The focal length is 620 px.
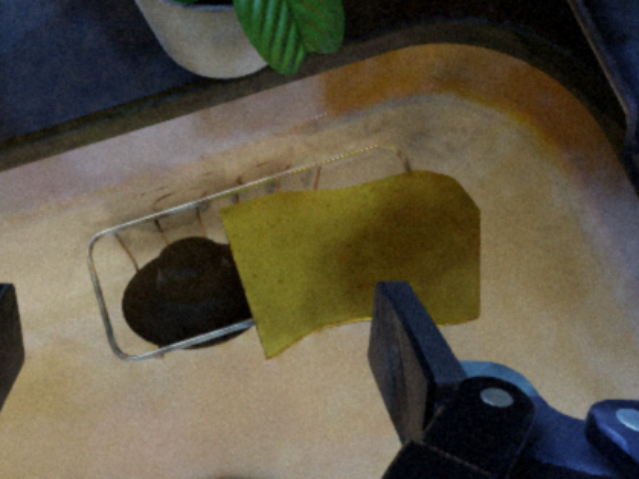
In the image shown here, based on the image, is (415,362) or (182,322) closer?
(415,362)

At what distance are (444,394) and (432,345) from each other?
1.1cm

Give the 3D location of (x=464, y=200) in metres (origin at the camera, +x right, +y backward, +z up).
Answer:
(0.068, -0.313, 0.019)

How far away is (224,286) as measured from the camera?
0.32m

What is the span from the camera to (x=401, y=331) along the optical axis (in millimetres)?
126

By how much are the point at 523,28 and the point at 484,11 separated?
1.8 cm

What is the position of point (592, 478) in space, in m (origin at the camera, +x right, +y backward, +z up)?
(0.039, -0.099, -0.035)

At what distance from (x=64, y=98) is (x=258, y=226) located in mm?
109

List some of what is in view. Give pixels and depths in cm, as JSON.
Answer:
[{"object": "wire sink caddy", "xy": [321, 163], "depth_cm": 32.4}, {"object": "yellow sponge", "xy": [424, 229], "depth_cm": 30.8}]

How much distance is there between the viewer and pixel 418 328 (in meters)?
0.12

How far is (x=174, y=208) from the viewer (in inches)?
12.20

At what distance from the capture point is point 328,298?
29.6 centimetres

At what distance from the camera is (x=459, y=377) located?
111 millimetres

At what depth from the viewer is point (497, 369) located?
0.392 feet

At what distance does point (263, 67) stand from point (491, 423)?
194mm

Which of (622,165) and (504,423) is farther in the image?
(622,165)

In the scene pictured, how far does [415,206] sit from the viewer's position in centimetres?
31.0

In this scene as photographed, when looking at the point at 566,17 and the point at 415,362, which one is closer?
the point at 415,362
